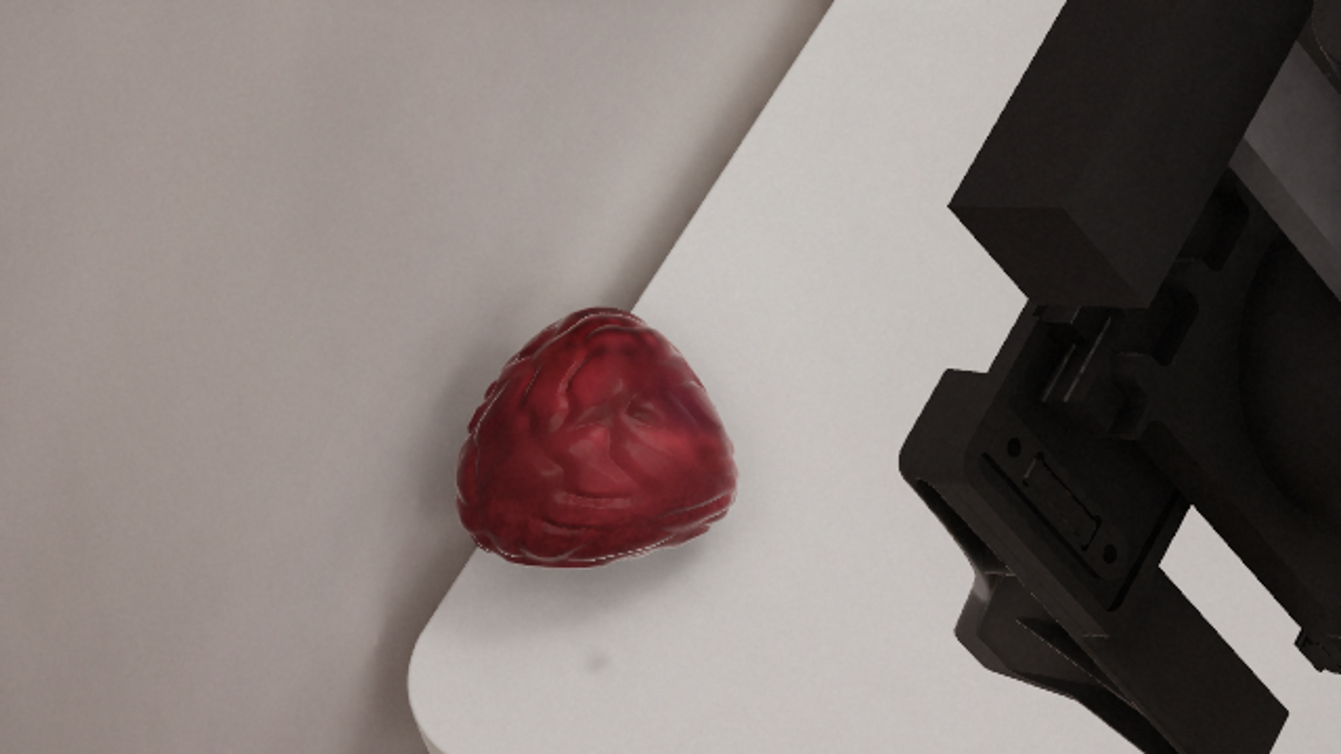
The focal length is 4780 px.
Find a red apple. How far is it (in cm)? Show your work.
Pixel: (598, 380)
Edge pixels: (457, 513), (705, 389)
Span in pixels = sqrt((705 - 457)**2 + (513 - 389)**2) = 277 px
Actual span ~ 7.1 cm
Depth = focal length * actual span / span in pixels = 4780 * 7.1 / 277 = 122.5 cm
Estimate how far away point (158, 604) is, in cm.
114.3
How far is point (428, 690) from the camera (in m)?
1.241
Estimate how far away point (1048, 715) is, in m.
1.214
